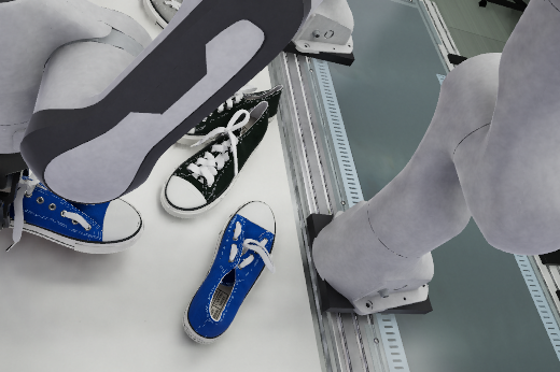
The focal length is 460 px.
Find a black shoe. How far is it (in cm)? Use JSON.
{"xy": [195, 187], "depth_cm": 74.1}
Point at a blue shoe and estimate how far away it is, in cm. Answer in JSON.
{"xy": [236, 257], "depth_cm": 66.8}
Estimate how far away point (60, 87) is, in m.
0.356
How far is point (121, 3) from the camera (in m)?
0.964
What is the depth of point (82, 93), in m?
0.346
